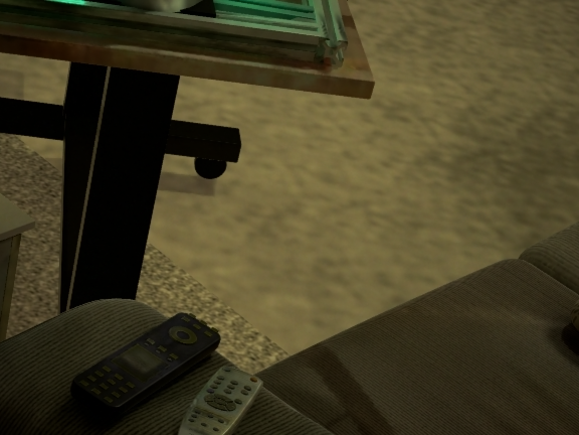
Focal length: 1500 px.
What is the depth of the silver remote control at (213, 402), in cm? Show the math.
Physical span ≈ 4.8 cm
Edges: (199, 393), (241, 421)
Span in pixels = √((241 - 199)² + (421 - 393)²) = 50 px
Depth = focal length · physical span / span in pixels = 1500 · 4.8 / 50 = 144.0 cm
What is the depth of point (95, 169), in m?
1.988
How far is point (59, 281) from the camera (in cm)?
247.4
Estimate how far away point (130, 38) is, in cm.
189.4
